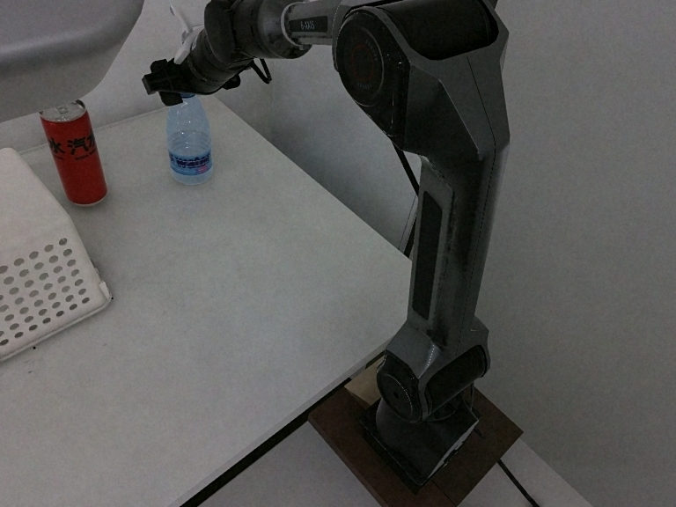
From the lens, the soda can @ (x=87, y=175) is about 71.0 centimetres away.
Along the camera's viewing axis, the clear blue water bottle @ (x=189, y=152) is 75.9 centimetres out.
In the real scene, the white basket @ (x=32, y=209) and the soda can @ (x=87, y=175) are separated by 18.1 centimetres, point to point.
The white basket @ (x=32, y=209) is at a depth of 54.1 centimetres.
From where the picture was taken, pixel (x=482, y=234) is about 36.7 centimetres away.
